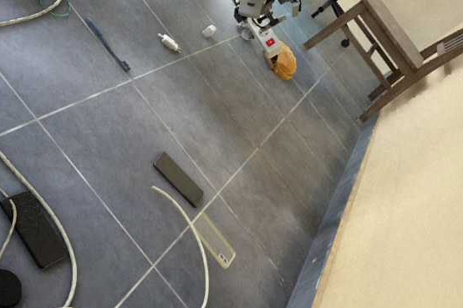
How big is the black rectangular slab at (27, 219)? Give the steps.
True size ≈ 14.3 cm
Opposite edges: (12, 195), (54, 262)
Size in pixels = √((54 - 12)² + (262 - 195)²) = 79 px
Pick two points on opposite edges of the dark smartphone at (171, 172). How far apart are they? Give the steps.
True size ≈ 16.0 cm
Opposite edges: (157, 157), (199, 201)
Size in pixels = √((199 - 157)² + (201 - 157)²) = 61 px
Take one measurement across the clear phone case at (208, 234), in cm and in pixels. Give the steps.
True size ≈ 14.9 cm
Opposite edges: (195, 217), (231, 262)
Size in pixels = √((231 - 195)² + (262 - 217)²) = 58 px
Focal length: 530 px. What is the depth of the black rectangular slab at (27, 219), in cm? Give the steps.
Distance from the camera = focal length × true size / size in pixels = 530 × 14.3 / 79 = 95.9 cm
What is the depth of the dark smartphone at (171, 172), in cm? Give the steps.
Distance from the camera = focal length × true size / size in pixels = 530 × 16.0 / 61 = 139.0 cm
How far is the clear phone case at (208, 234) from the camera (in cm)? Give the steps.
Distance from the camera = focal length × true size / size in pixels = 530 × 14.9 / 58 = 136.2 cm
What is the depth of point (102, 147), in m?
1.237
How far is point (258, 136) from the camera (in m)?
1.907
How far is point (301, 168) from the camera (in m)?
2.040
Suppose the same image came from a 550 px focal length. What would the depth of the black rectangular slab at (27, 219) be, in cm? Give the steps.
Distance from the camera = focal length × true size / size in pixels = 550 × 14.3 / 79 = 99.6 cm
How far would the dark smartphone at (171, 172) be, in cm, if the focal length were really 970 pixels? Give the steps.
Distance from the camera = focal length × true size / size in pixels = 970 × 16.0 / 61 = 254.4 cm
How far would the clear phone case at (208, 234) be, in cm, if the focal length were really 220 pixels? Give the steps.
Distance from the camera = focal length × true size / size in pixels = 220 × 14.9 / 58 = 56.5 cm
